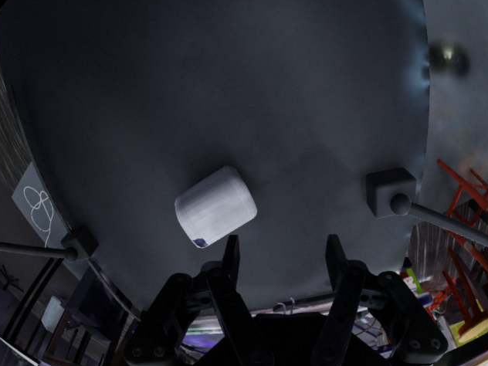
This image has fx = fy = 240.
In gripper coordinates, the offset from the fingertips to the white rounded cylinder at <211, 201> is 6.8 cm to the left, 0.3 cm up and 6.6 cm forward.
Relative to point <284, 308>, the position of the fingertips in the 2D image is higher.
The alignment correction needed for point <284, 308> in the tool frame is 1.4 cm to the right and 25.9 cm down.
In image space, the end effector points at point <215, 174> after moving up.
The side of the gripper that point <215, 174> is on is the left.
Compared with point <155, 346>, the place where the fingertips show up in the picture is higher.
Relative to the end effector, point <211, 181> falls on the left.
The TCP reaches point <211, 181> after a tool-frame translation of 7.6 cm to the left, 1.3 cm up and 9.9 cm forward.
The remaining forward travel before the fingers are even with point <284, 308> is 15.6 cm.
